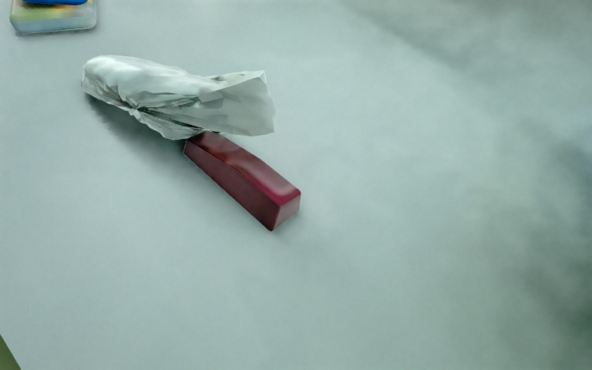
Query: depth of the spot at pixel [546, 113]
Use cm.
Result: 63.7
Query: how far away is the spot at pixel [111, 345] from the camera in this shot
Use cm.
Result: 38.9
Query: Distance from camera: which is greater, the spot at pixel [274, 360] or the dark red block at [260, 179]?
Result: dark red block at [260, 179]
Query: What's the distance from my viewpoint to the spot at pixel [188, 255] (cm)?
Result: 44.8
